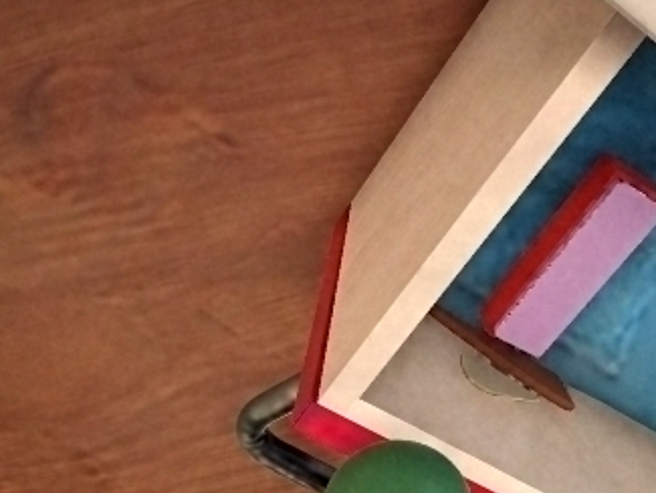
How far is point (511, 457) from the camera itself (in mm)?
157

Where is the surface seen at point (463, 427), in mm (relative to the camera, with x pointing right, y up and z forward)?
(28, -37, 156)

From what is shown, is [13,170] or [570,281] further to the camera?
[13,170]

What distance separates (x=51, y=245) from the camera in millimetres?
240

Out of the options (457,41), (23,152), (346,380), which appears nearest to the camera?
(346,380)

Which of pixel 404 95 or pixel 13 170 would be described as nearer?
pixel 404 95

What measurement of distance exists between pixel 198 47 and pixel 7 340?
0.119 m

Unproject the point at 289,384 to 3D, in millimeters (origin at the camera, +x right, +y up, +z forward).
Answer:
(-10, -36, 207)

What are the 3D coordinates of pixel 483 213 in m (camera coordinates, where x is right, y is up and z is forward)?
(0.026, 0.005, 0.124)

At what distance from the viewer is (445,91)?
18.2 centimetres

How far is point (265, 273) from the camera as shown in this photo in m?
0.237

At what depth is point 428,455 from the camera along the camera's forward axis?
8.7 centimetres

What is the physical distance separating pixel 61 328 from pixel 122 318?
0.066ft

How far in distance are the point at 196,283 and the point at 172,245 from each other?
0.047ft

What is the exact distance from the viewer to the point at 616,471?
17.5cm

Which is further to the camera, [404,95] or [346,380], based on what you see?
[404,95]

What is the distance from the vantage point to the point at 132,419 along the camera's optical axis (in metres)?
0.271

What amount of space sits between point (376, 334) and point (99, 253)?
127 millimetres

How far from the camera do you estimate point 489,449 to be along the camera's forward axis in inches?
6.11

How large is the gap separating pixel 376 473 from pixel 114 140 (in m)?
0.160

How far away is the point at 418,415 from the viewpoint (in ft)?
0.498

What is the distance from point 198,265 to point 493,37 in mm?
116

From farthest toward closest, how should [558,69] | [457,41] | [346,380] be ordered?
[457,41]
[346,380]
[558,69]
